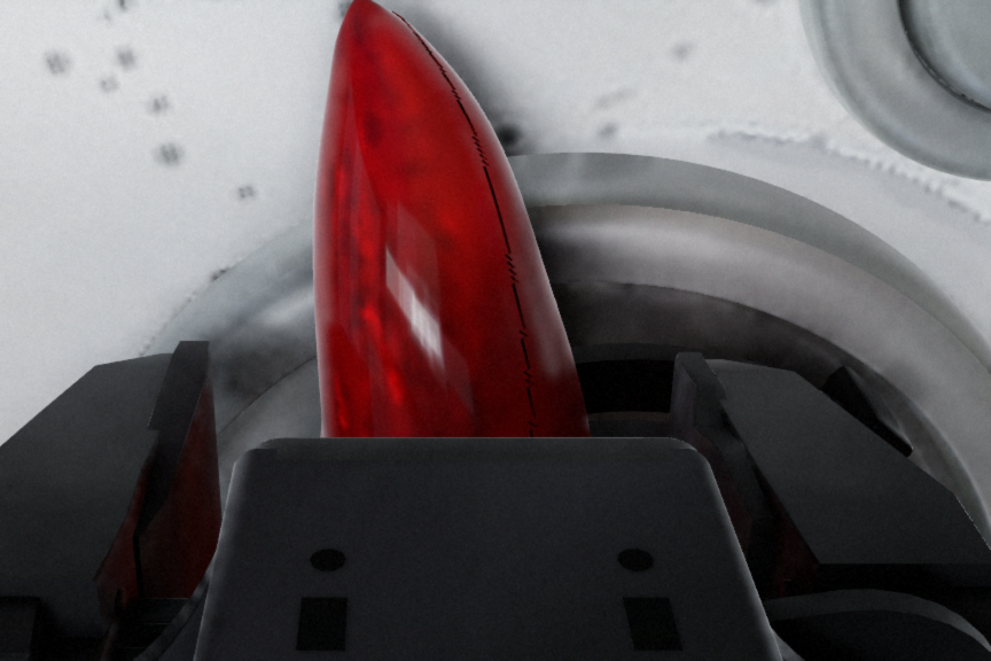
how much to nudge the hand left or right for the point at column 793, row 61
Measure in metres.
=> right: 0.041 m
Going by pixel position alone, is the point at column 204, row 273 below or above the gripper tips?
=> above
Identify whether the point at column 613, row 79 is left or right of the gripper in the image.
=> right
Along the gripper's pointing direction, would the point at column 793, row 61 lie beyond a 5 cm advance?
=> nope
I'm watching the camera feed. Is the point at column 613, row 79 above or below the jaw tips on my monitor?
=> above
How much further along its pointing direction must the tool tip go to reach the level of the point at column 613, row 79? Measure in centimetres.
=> 2.4 cm
